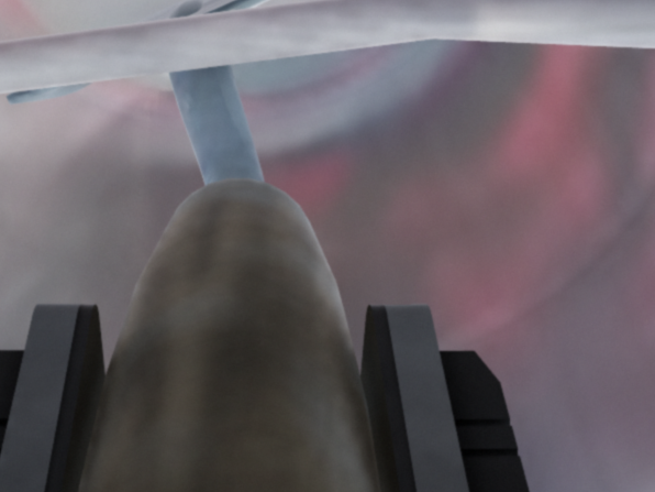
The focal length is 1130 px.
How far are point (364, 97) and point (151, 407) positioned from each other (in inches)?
12.00

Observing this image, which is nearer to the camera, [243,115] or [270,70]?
[243,115]

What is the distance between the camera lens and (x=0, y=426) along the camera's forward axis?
0.385 feet

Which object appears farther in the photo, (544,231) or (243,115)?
(544,231)

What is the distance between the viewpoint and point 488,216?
0.356m

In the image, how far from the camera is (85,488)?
10.7cm

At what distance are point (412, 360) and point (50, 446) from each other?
1.54 inches

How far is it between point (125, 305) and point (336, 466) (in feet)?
0.908

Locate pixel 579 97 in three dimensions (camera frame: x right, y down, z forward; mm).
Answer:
(72, -42, 328)

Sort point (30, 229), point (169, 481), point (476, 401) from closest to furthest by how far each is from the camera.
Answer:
point (169, 481)
point (476, 401)
point (30, 229)

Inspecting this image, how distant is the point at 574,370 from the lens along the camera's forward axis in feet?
1.045

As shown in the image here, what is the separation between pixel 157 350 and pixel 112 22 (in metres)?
0.284

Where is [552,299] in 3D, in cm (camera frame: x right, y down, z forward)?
(6.4, 1.5, 33.1)

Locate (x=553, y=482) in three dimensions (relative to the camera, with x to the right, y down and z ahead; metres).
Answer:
(0.061, 0.064, 0.314)

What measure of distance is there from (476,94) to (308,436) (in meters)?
0.278

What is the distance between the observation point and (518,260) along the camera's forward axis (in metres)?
0.342

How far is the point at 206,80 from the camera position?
0.209 m

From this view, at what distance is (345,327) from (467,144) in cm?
23.5

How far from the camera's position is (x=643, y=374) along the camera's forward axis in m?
0.299

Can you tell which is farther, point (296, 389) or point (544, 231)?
point (544, 231)

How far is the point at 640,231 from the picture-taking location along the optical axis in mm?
305

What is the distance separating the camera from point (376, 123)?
398 millimetres

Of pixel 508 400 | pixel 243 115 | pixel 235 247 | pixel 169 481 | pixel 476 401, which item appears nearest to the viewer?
pixel 169 481
